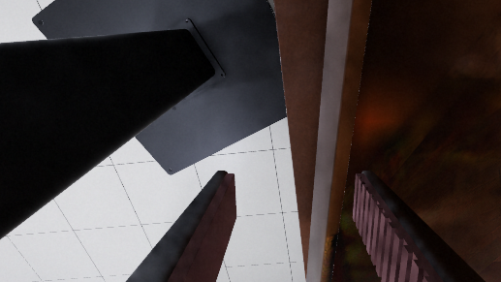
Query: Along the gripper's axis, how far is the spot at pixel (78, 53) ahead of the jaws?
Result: 0.201 meters.
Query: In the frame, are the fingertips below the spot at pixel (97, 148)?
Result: Yes.
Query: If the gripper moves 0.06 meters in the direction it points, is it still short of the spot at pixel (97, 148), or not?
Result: Yes.
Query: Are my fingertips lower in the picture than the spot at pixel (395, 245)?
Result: No.
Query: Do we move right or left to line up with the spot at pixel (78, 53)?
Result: Left.
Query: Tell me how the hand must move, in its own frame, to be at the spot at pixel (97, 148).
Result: Left: 0.200 meters; down: 0.034 meters; forward: 0.146 meters.
